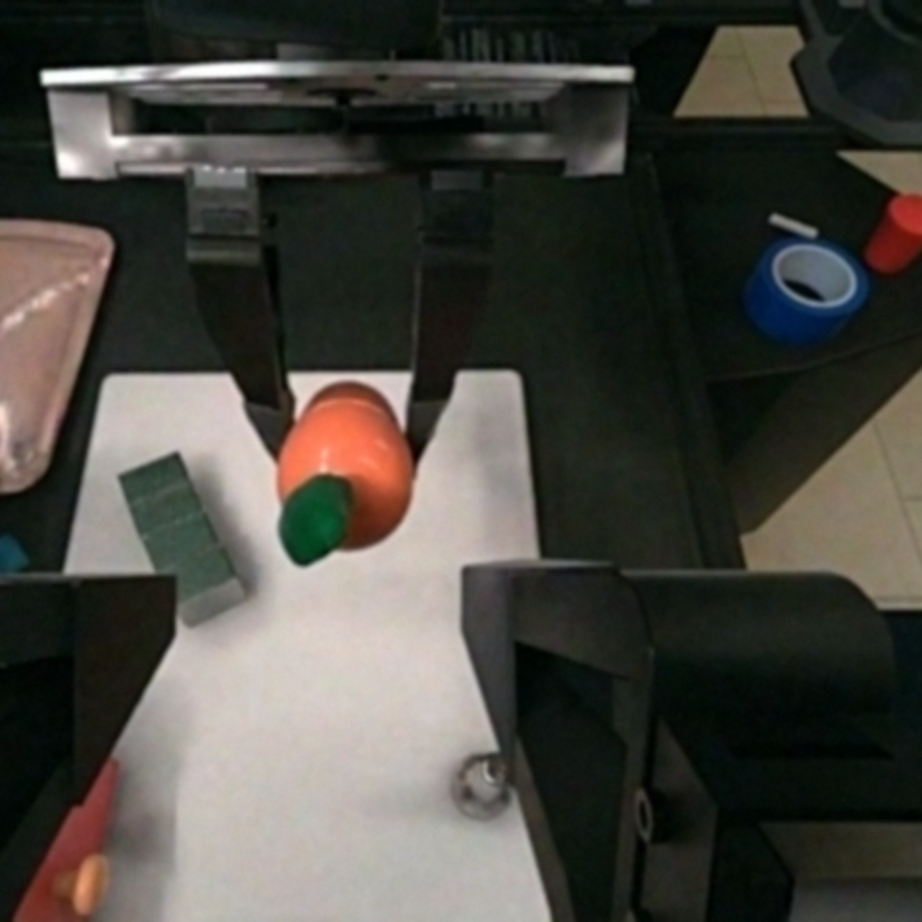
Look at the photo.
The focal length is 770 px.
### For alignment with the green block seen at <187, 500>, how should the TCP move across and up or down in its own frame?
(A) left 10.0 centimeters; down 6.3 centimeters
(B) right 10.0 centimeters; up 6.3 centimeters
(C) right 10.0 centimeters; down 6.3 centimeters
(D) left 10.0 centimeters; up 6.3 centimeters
(A)

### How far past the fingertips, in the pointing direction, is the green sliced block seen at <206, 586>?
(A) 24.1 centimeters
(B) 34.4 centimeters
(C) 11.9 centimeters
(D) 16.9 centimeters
(A)

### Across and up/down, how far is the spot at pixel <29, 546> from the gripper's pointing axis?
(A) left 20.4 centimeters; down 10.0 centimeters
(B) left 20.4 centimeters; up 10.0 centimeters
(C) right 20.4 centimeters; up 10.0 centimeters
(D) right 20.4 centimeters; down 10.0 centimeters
(A)

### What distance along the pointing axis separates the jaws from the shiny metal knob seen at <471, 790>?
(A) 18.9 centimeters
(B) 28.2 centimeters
(A)

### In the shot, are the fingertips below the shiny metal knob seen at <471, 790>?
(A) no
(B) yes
(A)

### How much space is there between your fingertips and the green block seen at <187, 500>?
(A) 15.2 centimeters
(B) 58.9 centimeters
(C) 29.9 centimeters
(C)

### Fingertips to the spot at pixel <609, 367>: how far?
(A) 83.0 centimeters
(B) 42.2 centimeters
(B)

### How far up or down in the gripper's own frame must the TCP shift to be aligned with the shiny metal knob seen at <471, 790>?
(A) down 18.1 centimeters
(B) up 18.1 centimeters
(A)

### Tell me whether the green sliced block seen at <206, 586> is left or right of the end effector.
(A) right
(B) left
(B)

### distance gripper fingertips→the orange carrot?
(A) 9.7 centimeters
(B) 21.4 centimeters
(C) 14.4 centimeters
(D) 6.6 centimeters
(D)

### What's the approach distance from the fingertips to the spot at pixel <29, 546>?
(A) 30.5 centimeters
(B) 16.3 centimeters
(A)

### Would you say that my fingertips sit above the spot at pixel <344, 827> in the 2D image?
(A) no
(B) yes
(B)

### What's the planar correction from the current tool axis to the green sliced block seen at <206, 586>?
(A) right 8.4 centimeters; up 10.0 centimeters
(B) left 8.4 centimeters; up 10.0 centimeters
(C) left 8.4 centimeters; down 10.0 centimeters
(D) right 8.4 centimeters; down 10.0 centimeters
(C)

